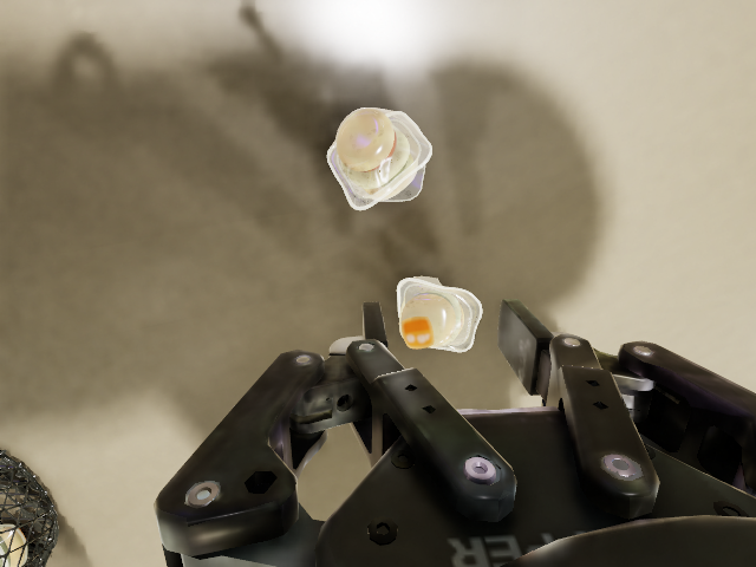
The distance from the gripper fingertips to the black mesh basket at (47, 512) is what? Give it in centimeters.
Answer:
23.3 cm.
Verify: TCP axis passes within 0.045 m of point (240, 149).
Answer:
No.
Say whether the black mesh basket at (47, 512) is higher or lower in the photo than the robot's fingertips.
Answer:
Lower.
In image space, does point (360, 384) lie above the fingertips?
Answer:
No.
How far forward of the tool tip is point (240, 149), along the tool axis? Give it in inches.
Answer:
1.1 in.
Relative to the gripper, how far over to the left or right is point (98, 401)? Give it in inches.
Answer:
6.5 in to the left.
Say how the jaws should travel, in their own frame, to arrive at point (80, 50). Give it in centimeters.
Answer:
13.8 cm to the left, 10.4 cm up, 2.8 cm forward.
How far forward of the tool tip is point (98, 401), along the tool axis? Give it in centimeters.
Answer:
2.8 cm.
